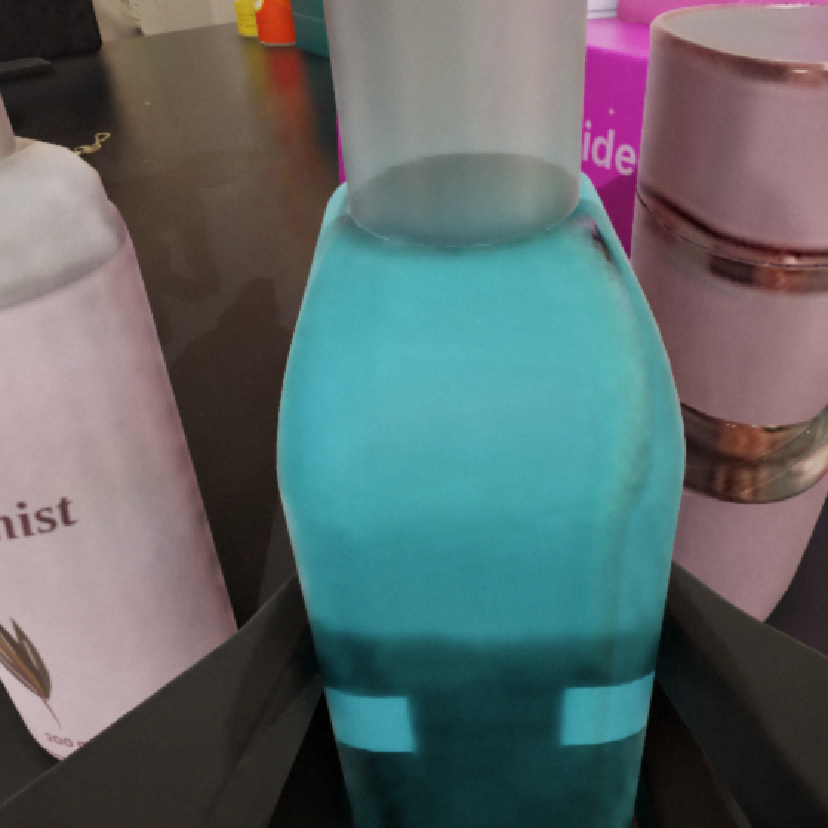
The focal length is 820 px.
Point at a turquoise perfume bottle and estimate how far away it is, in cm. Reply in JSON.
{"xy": [532, 619], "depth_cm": 6.9}
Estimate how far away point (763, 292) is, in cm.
14.9
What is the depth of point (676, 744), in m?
0.098
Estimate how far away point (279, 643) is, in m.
0.079
